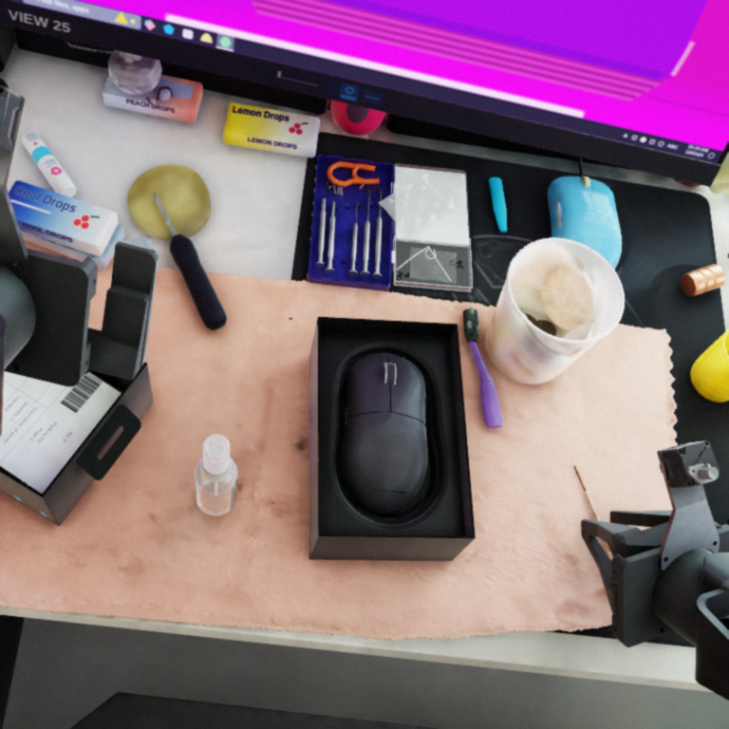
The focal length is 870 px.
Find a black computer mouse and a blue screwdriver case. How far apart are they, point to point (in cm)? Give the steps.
Black computer mouse: at (380, 420), depth ≈ 62.6 cm
Blue screwdriver case: at (343, 225), depth ≈ 78.3 cm
Offset in the image plane ≈ 16.7 cm
Depth offset = 78.3 - 62.6 = 15.7 cm
Straight-line distance = √(offset in the image plane² + depth offset²) = √(16.7² + 15.7²) = 22.9 cm
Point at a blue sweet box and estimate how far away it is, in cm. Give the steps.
Pixel: (52, 207)
Edges: (52, 241), (67, 196)
Size in pixels = √((67 - 52)² + (241 - 196)²) = 47 px
True size ≈ 3.9 cm
Distance from the camera = focal length × true size / size in pixels = 870 × 3.9 / 47 = 72.2 cm
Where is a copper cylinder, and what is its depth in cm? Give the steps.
Pixel: (692, 283)
Edges: (681, 287), (724, 273)
Size in pixels = √((724 - 681)² + (287 - 273)²) = 45 px
True size ≈ 3.9 cm
Distance from the camera = focal length × true size / size in pixels = 870 × 3.9 / 45 = 75.4 cm
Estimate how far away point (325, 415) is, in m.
0.647
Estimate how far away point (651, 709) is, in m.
1.363
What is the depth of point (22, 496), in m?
0.606
